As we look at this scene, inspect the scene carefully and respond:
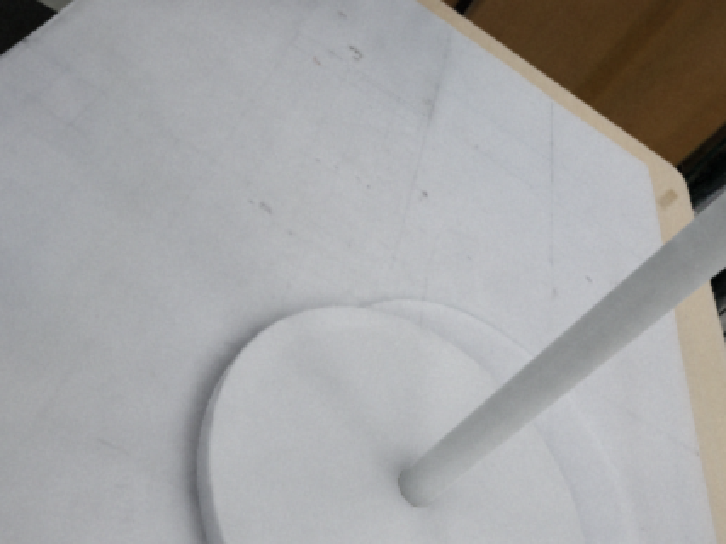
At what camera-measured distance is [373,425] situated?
377 millimetres

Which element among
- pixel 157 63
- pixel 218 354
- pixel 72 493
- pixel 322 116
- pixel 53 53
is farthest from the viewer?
pixel 322 116

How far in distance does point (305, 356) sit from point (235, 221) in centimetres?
9.5

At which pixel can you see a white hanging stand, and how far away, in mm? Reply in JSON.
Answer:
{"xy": [334, 434], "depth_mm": 361}

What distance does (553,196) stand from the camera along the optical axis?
2.176 ft

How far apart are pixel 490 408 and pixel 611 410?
22.3 cm

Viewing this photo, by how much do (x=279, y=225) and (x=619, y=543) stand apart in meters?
0.26

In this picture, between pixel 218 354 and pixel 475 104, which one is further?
pixel 475 104

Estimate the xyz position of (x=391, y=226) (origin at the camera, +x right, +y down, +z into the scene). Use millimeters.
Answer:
(19, -29, 508)

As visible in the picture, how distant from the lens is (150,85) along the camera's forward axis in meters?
0.47

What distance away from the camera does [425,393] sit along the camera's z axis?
0.41 m

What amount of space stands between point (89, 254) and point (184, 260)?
48mm

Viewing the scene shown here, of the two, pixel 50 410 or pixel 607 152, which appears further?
pixel 607 152

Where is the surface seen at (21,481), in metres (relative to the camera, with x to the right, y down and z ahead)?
(-0.124, 0.076, 0.284)

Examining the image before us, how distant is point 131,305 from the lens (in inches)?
14.14

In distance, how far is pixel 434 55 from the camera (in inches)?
28.13

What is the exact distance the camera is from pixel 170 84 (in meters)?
0.48

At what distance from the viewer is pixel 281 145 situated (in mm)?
500
